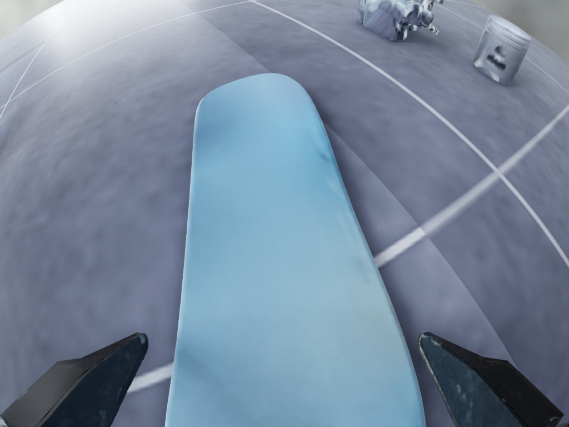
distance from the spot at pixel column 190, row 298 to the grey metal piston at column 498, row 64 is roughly 36 centimetres
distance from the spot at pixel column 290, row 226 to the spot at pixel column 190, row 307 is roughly 5 centimetres
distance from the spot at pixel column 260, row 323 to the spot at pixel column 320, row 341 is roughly 2 centimetres
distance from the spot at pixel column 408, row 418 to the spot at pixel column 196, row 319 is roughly 8 centimetres
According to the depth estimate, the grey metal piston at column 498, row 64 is 21 centimetres from the camera.
